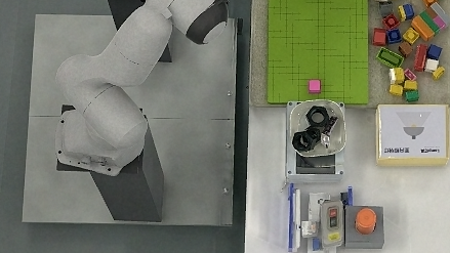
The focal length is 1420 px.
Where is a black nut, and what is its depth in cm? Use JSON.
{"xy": [297, 145], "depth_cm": 347.8}
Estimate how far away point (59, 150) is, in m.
3.58
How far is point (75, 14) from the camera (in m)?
4.44
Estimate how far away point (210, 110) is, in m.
4.31
